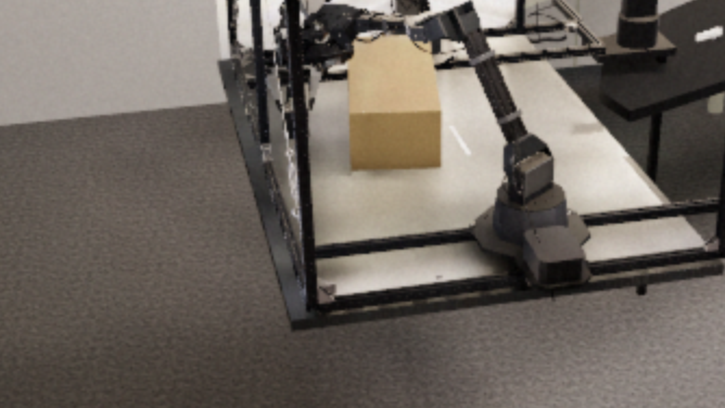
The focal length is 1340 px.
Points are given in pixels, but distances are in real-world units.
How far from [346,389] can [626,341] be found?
0.75m

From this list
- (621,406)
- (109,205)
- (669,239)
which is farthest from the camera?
(109,205)

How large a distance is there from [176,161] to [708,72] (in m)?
1.90

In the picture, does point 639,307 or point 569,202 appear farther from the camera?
point 639,307

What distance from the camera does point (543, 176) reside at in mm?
2389

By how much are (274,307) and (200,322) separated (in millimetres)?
207

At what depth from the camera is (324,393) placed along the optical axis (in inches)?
130.21

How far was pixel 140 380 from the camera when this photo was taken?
3377 mm

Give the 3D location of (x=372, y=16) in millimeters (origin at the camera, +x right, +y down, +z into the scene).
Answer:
(18, -350, 2507)

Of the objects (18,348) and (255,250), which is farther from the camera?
(255,250)

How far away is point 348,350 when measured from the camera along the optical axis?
11.393ft

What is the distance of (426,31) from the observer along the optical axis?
2370 millimetres

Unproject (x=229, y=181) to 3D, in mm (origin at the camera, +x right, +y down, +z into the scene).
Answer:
(-433, -74, 4349)

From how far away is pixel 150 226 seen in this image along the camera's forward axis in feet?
13.42

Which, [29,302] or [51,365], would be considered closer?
[51,365]

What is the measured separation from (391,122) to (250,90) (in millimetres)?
550

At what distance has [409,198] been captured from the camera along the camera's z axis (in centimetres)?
262.2

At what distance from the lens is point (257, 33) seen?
2.64 m

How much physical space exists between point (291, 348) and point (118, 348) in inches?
17.98

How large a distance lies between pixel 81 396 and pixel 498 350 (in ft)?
3.48

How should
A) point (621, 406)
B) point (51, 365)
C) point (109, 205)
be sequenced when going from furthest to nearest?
point (109, 205) > point (51, 365) > point (621, 406)

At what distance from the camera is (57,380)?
11.112 feet

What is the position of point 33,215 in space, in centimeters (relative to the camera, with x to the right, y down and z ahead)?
(-102.3, 3.7, 417.4)
